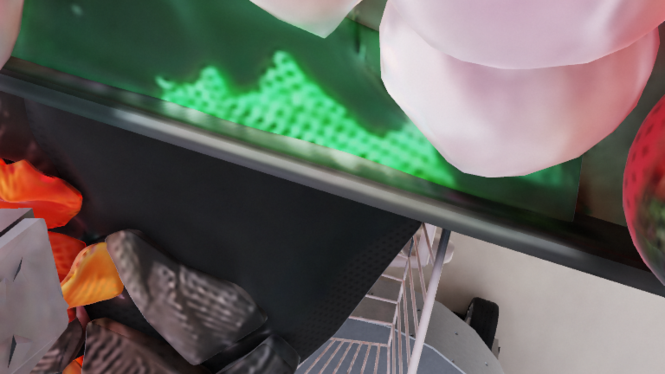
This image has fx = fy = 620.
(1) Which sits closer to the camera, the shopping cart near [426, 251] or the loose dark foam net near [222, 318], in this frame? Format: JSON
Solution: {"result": "loose dark foam net"}
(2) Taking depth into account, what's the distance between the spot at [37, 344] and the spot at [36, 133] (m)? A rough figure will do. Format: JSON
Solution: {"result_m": 0.48}
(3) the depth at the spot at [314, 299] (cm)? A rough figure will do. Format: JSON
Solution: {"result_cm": 53}
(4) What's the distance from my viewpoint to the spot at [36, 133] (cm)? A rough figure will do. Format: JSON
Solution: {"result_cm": 50}
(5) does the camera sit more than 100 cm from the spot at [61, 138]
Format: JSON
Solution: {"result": false}
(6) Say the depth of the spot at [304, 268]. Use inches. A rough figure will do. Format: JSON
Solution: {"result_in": 20}
